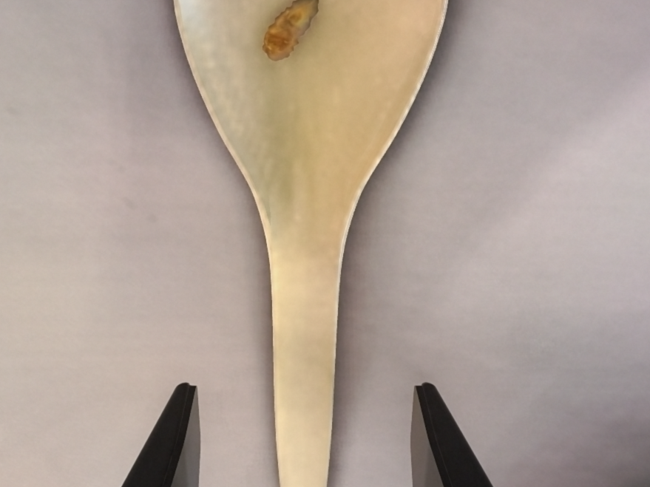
(1) Tell me: the cream spoon near (304,16) or the point at (586,174), which is nearer the camera?
Solution: The cream spoon near (304,16)
(2) How far back from the lens is the point at (364,433)?
Solution: Around 6.7 in
(3) From where this photo was taken, how far away is the point at (282,435)?
Solution: Around 6.2 in
(4) Say the depth of the point at (22,437).
Solution: Around 6.7 in
(5) How far is the point at (329,403) from where the picture was taken?
Solution: Around 5.9 in
